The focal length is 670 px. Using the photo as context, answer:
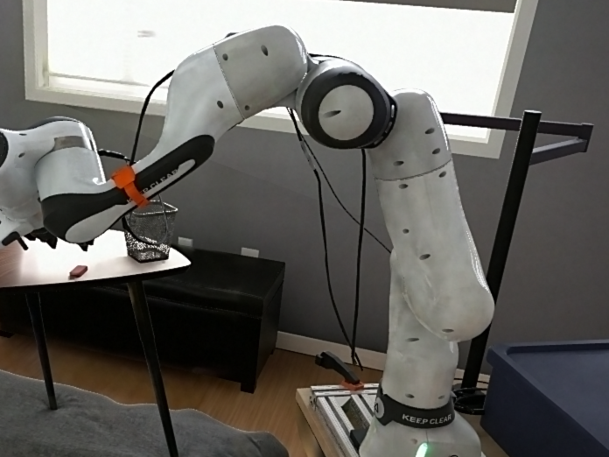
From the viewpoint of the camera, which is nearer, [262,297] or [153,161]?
[153,161]

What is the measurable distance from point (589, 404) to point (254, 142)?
76.43 inches

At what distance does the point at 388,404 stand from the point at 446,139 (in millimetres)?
429

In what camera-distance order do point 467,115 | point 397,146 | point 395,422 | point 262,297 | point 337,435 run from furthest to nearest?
1. point 262,297
2. point 467,115
3. point 337,435
4. point 395,422
5. point 397,146

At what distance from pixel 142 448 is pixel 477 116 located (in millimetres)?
1087

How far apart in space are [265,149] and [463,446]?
1.944 meters

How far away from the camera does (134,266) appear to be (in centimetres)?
132.2

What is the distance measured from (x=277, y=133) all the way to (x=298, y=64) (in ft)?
6.467

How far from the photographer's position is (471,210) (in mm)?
2817

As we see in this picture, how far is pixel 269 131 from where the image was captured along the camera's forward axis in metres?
2.860

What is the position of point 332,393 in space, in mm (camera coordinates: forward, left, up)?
(1355, -56, -336)

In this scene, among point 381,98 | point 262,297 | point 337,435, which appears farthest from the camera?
point 262,297

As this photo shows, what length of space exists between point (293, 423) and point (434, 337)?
5.362ft

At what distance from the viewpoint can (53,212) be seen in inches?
33.85

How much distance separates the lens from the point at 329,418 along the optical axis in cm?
127.2

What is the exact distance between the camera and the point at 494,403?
1334 mm

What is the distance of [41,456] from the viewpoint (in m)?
1.460

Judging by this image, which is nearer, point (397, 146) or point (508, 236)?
point (397, 146)

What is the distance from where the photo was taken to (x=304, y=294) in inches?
119.85

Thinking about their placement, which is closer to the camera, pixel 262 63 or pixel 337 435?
pixel 262 63

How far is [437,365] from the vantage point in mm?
1054

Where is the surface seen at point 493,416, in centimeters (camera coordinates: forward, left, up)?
(133.9, -36.4, -36.8)

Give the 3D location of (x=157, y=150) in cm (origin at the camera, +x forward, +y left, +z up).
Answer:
(88.0, 19.7, 10.5)
